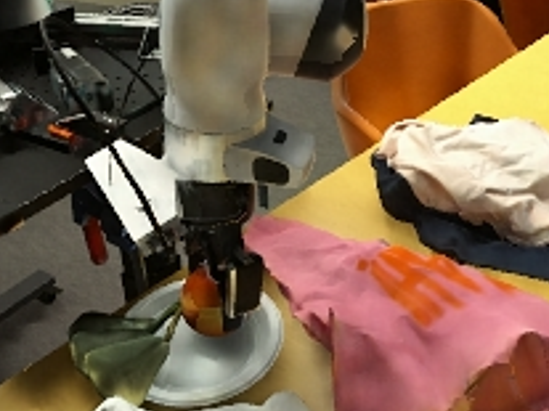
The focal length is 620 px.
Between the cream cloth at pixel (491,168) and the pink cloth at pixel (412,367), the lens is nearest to the pink cloth.
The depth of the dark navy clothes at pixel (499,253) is 75 cm.
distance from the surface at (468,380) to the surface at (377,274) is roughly 14 cm
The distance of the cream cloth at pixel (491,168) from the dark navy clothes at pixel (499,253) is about 12 cm.
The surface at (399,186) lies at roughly 80 cm from the camera.
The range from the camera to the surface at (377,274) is 66 cm.
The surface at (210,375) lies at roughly 61 cm from the camera.
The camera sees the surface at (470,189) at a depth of 76 cm.
